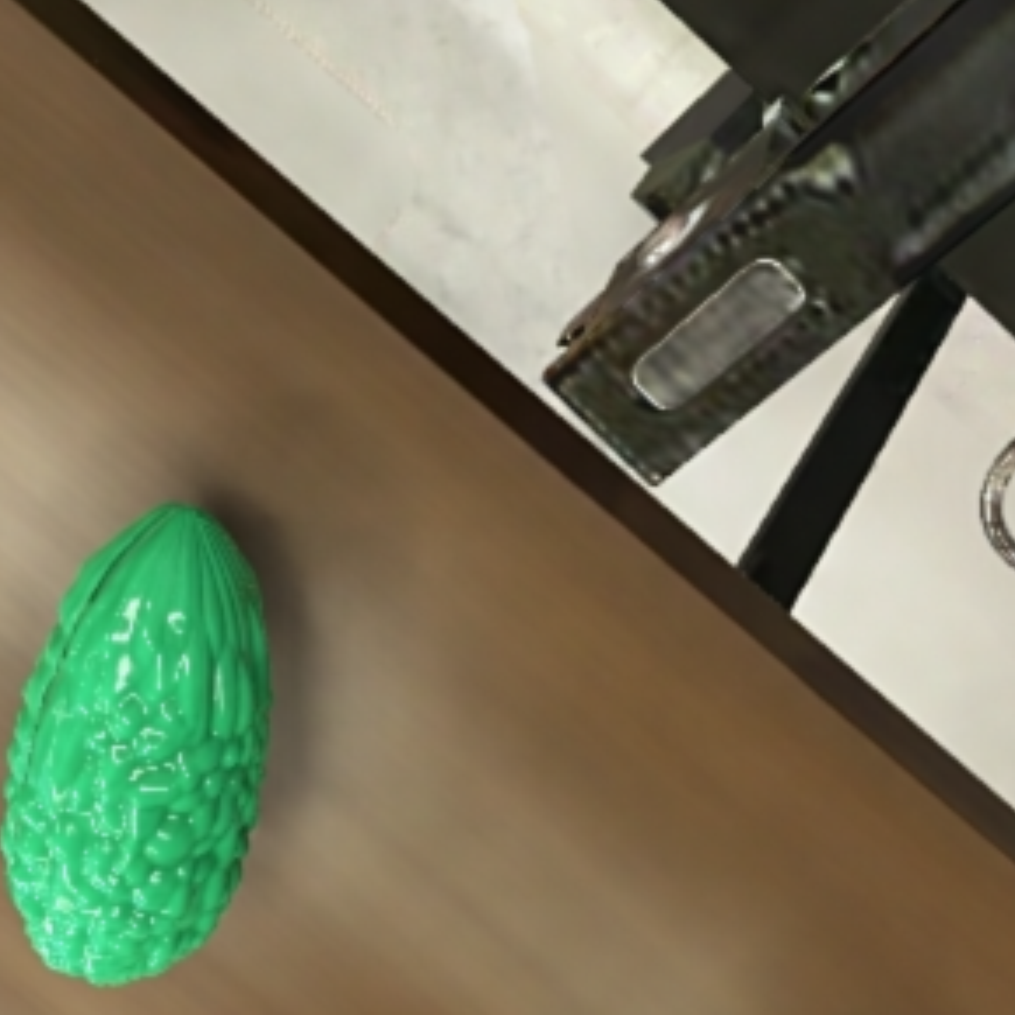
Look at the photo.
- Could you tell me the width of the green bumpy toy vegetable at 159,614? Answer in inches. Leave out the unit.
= 1.6
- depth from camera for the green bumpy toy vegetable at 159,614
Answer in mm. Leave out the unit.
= 206
